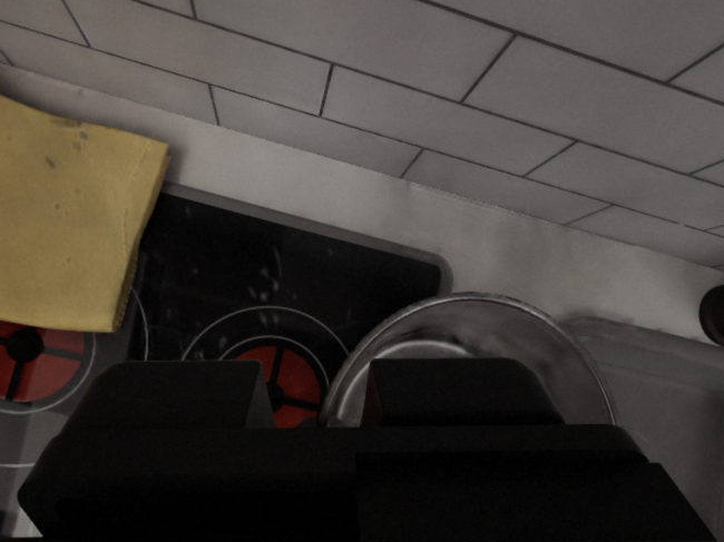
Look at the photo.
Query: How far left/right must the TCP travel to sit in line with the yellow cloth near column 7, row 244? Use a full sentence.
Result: Relative to the jaws, the side-to-side position of the yellow cloth is 139 millimeters left.
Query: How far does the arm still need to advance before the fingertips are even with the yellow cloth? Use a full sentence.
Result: Projected onto the approach axis, the distance from the fingertips to the yellow cloth comes to 69 millimeters.
